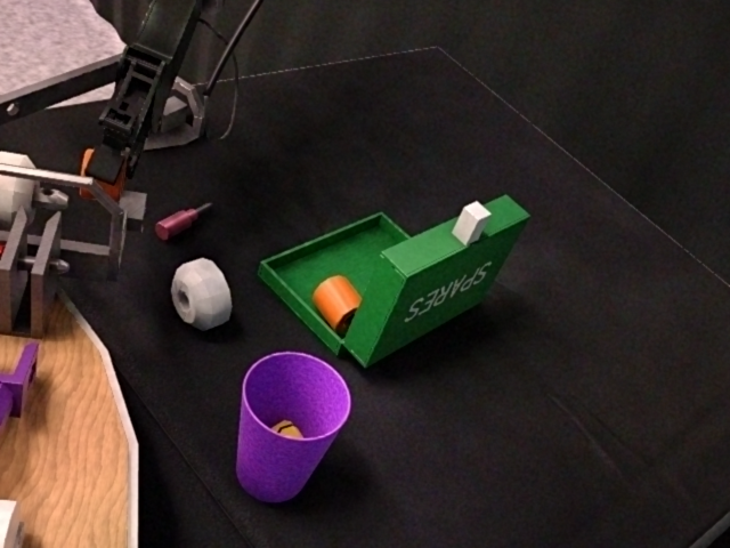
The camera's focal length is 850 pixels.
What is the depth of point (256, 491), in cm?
52.0
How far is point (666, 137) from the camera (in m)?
1.122
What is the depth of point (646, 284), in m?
0.799
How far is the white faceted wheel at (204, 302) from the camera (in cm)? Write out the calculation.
Actual span ≈ 4.9 cm
Edges: (188, 262), (214, 327)
Span in pixels = √((214 - 188)² + (327 - 262)²) = 70 px
Distance from the camera = focal length × actual span / span in pixels = 850 × 4.9 / 70 = 59.5 cm
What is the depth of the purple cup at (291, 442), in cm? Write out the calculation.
Actual span ≈ 9.1 cm
Edges: (287, 499), (300, 353)
Span in pixels = √((300 - 287)² + (499 - 353)²) = 147 px
Distance from the camera = focal length × actual span / span in pixels = 850 × 9.1 / 147 = 52.6 cm
